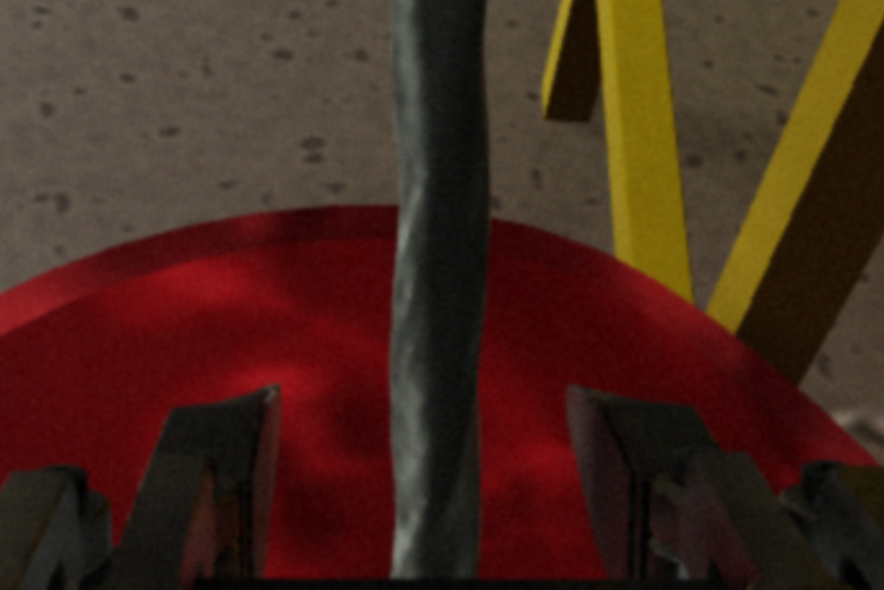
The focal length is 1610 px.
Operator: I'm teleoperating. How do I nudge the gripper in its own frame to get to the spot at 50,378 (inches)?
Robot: left 3.6 / down 2.0 / forward 7.3
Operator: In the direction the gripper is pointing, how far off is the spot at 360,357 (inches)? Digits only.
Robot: 8.7
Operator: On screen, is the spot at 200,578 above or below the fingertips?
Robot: Below.
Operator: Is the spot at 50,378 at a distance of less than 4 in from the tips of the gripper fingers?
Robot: No.
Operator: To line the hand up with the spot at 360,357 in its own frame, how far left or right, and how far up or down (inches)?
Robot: left 0.4 / down 2.2
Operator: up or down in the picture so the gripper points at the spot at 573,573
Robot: down
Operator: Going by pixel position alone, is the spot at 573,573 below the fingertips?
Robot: Yes.
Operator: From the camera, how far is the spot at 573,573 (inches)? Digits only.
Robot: 20.3
